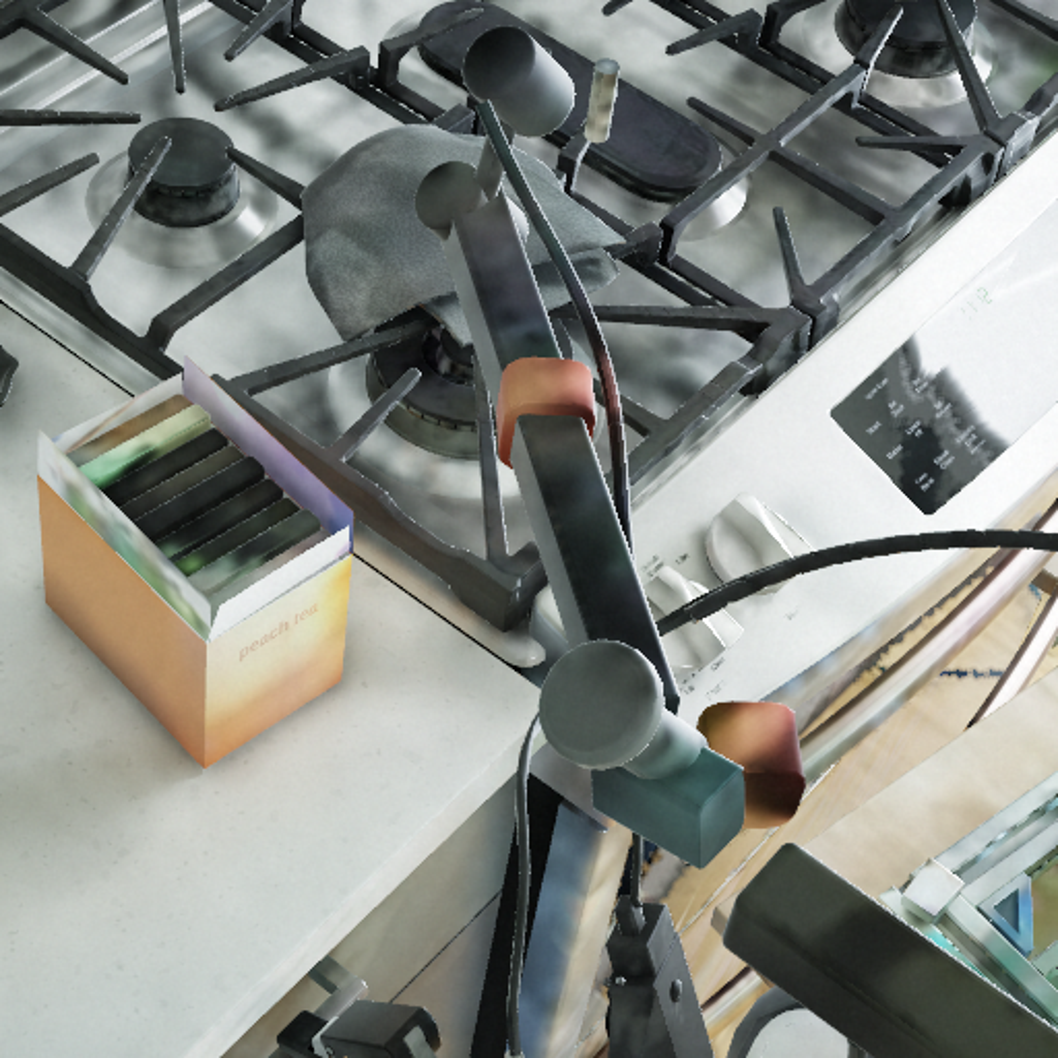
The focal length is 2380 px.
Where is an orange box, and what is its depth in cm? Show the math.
Position in the image: (100, 561)
Opposite edges: (74, 427), (326, 690)
Size in pixels = sqrt((326 - 74)**2 + (690 - 427)**2) = 364 px
Physical size ~ 18.2 cm
Distance from the camera = focal length * physical size / size in pixels = 2380 * 18.2 / 364 = 119.0 cm
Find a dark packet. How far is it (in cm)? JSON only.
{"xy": [203, 490], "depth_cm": 113.9}
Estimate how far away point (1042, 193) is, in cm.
148.9
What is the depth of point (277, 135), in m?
1.528
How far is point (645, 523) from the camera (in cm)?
126.9
